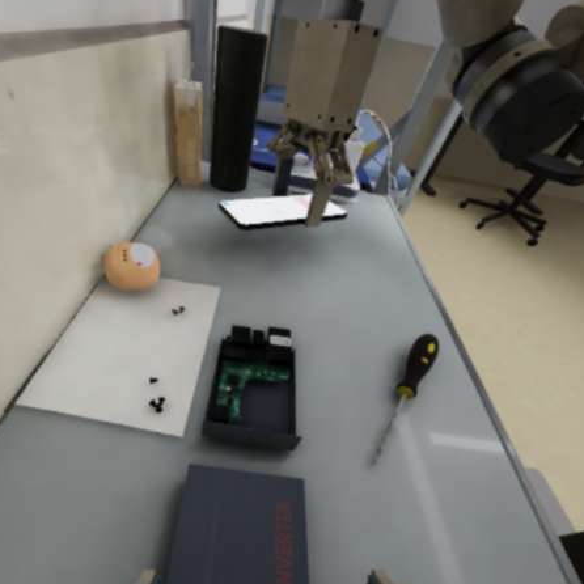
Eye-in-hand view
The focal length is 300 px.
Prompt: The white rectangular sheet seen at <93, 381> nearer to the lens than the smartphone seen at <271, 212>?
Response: yes

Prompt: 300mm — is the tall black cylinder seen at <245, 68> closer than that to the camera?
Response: no

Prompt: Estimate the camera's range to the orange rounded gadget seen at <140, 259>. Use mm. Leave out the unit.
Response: 290

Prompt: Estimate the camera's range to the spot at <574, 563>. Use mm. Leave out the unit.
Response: 393

